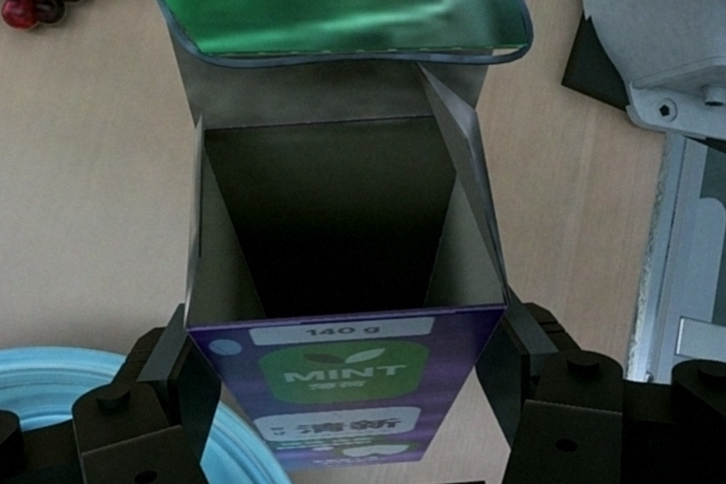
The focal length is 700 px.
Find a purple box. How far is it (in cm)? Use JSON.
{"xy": [355, 250], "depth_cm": 19.6}
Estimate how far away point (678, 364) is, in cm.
10.9
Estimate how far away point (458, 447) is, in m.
0.45
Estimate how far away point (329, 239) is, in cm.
18.8
